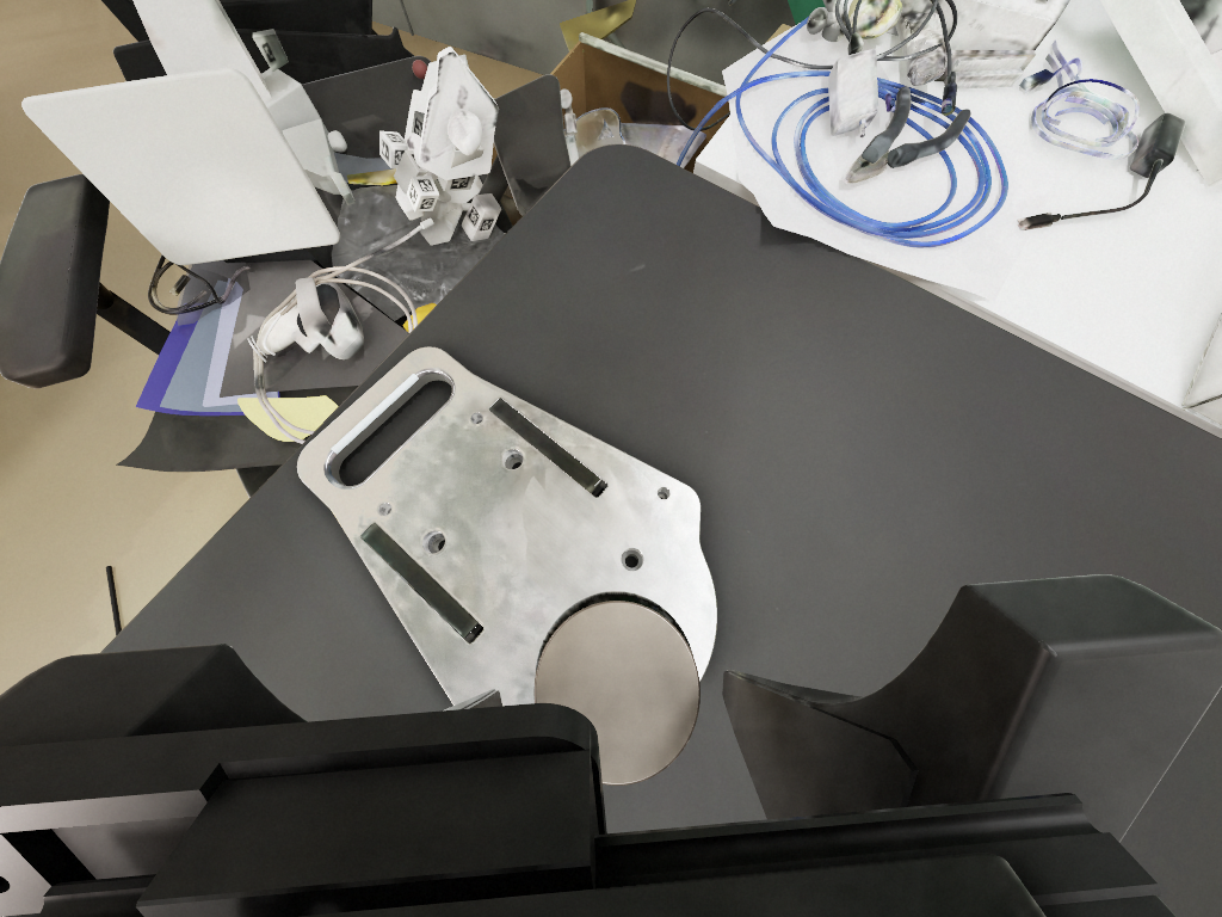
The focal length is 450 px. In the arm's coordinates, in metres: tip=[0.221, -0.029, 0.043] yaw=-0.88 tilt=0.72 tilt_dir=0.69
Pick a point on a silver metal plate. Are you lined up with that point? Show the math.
Silver metal plate: pixel (561, 542)
Where the gripper would land, going straight down: (611, 656)
Gap right in the picture ≈ -0.025 m
Gap up in the picture ≈ 0.066 m
Picture right, in the arm's axes = (cos(yaw), sin(yaw)) = (cos(-0.88), sin(-0.88)) = (0.637, -0.771)
Picture up, in the arm's axes = (-sin(yaw), cos(yaw)) = (0.771, 0.637)
Move = gap right × picture right + gap up × picture up = -0.025 × (0.637, -0.771) + 0.066 × (0.771, 0.637) = (0.035, 0.061) m
Goal = tip + move = (0.221, -0.029) + (0.035, 0.061) = (0.256, 0.032) m
Length of the move = √(0.035² + 0.061²) = 0.070 m
Lined up (within 0.02 m)? 0.070 ≥ 0.02, so no
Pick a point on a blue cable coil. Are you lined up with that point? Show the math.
Blue cable coil: pixel (838, 211)
Where the gripper would land, going straight down: (611, 656)
Gap right in the picture ≈ 0.230 m
Gap up in the picture ≈ 0.347 m
Picture right, in the arm's axes = (cos(yaw), sin(yaw)) = (cos(-0.88), sin(-0.88)) = (0.637, -0.771)
Picture up, in the arm's axes = (-sin(yaw), cos(yaw)) = (0.771, 0.637)
Move = gap right × picture right + gap up × picture up = 0.230 × (0.637, -0.771) + 0.347 × (0.771, 0.637) = (0.414, 0.044) m
Goal = tip + move = (0.221, -0.029) + (0.414, 0.044) = (0.635, 0.015) m
Length of the move = √(0.414² + 0.044²) = 0.416 m
Lined up (within 0.02 m)? 0.416 ≥ 0.02, so no
